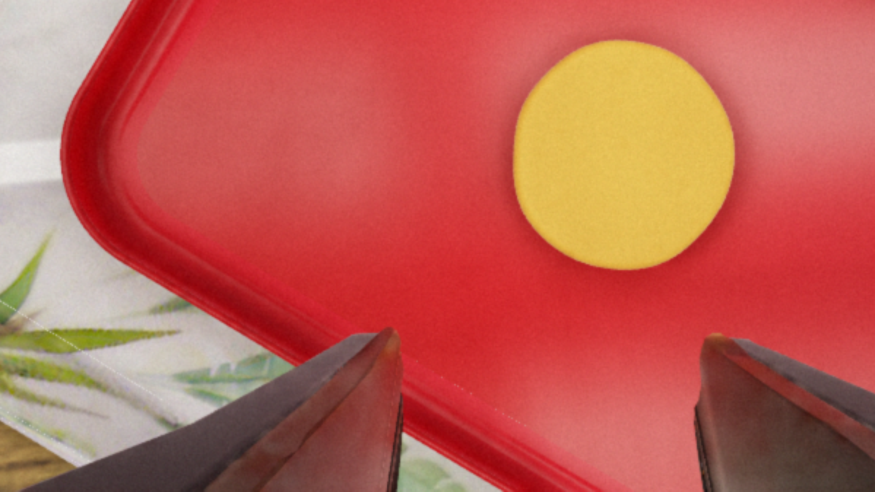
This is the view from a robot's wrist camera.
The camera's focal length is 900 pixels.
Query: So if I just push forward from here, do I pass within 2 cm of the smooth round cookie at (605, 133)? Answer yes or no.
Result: no
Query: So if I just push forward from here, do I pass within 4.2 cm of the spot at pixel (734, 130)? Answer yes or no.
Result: no
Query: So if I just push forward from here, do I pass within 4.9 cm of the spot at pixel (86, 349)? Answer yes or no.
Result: no
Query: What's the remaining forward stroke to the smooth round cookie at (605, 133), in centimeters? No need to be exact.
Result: 7 cm
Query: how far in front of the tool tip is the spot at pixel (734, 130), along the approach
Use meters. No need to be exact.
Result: 0.08 m
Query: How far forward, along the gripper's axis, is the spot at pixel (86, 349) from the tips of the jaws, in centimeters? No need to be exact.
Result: 5 cm
